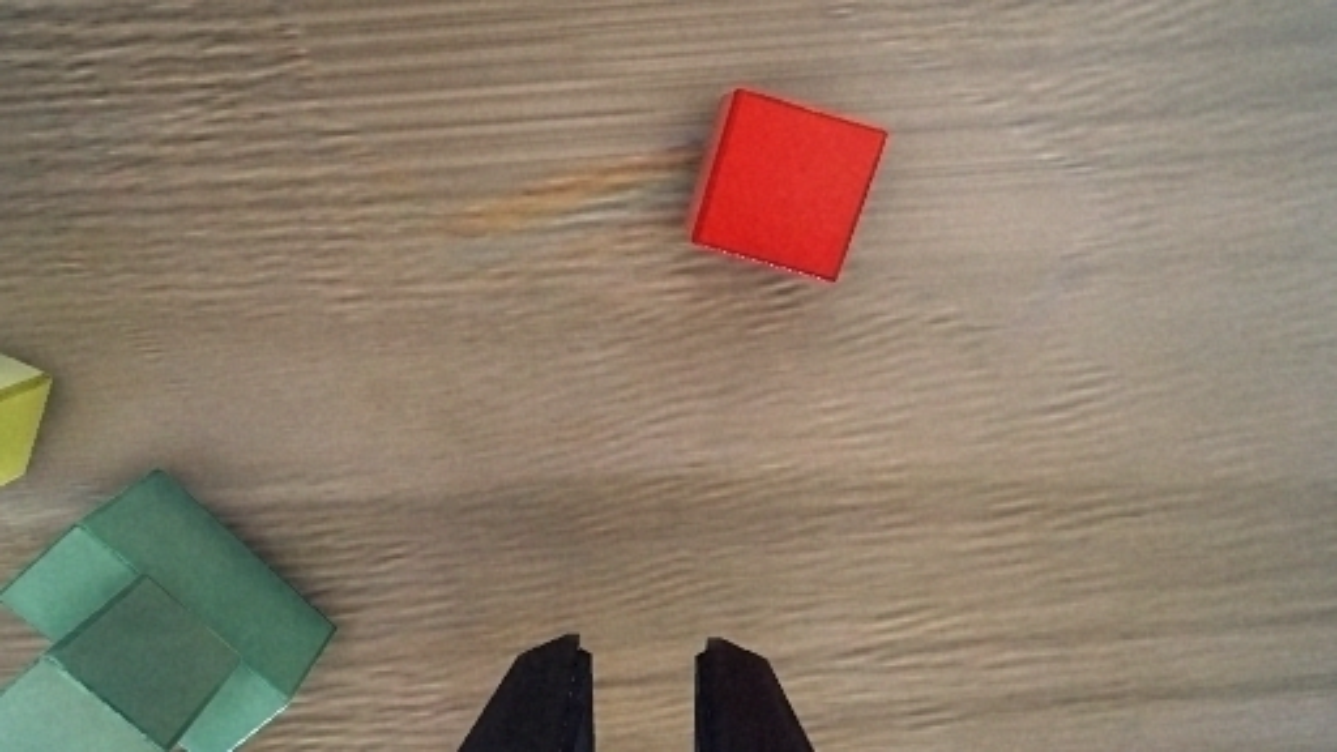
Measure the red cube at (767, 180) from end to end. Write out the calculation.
Physical size: about 3.2 cm
Endpoints: (702, 162), (861, 207)
Size in pixels = sqrt((861 - 702)^2 + (207 - 162)^2) = 165 px
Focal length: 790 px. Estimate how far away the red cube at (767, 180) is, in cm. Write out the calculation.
Distance = focal length * physical size / size in pixels = 790 * 3.2 / 165 = 15.3 cm
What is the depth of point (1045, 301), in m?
0.183
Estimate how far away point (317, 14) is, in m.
0.165
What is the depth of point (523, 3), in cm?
16.4
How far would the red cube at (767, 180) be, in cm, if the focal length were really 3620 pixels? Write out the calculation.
Distance = focal length * physical size / size in pixels = 3620 * 3.2 / 165 = 70.2 cm
